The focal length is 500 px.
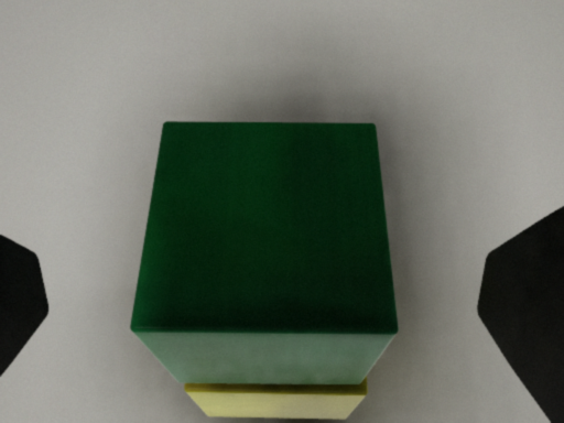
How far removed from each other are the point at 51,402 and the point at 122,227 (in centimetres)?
7.3

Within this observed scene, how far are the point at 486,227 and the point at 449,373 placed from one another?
6.7cm

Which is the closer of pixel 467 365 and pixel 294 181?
pixel 294 181

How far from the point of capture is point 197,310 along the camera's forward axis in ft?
0.305

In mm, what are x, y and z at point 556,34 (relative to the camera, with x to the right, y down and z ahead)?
(154, -99, 277)

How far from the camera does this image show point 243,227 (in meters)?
0.102

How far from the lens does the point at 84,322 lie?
0.638 ft

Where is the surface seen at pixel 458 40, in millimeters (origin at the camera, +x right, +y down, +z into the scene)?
(98, -95, 274)

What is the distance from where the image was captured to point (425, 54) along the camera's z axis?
269 millimetres

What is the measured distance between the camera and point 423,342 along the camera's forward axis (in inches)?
7.52

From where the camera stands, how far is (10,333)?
73 mm

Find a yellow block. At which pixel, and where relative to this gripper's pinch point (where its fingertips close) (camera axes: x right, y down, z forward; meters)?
(313, 398), offset (0.012, 0.041, 0.055)

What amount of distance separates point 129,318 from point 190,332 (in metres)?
0.114

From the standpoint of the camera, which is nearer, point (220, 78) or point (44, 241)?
point (44, 241)

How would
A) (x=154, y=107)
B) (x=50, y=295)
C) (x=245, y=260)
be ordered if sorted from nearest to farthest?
1. (x=245, y=260)
2. (x=50, y=295)
3. (x=154, y=107)

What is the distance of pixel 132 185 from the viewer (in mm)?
226

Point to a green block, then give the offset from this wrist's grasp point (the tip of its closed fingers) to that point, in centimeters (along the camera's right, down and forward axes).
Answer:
[299,206], offset (0.7, -1.3, 2.1)

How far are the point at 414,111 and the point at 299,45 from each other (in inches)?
2.92

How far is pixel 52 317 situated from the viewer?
0.641ft
